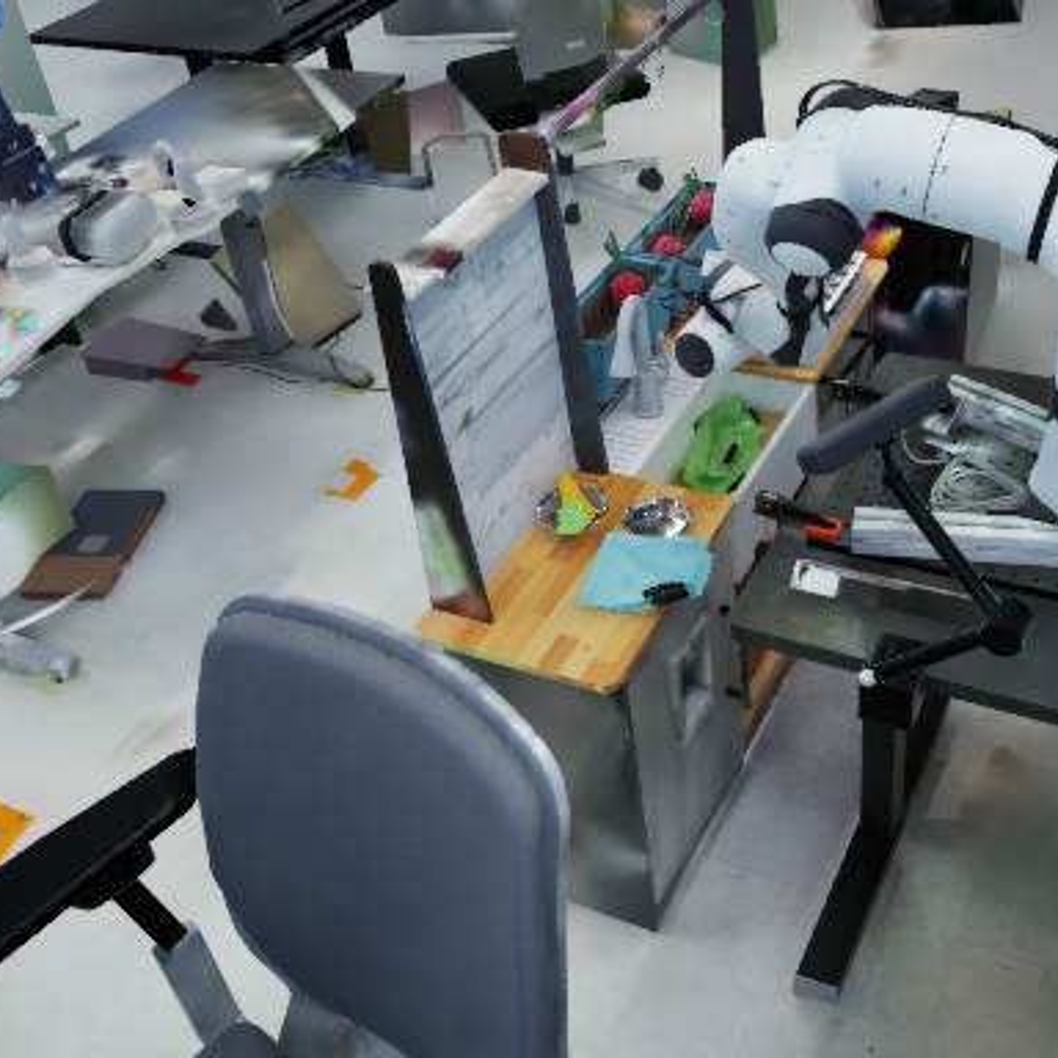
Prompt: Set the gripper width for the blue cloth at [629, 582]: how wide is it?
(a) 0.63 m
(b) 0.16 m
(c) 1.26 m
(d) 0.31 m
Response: (b)

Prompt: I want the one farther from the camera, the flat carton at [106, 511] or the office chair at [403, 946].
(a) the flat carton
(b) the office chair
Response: (a)

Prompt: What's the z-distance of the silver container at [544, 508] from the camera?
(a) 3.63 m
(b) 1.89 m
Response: (b)

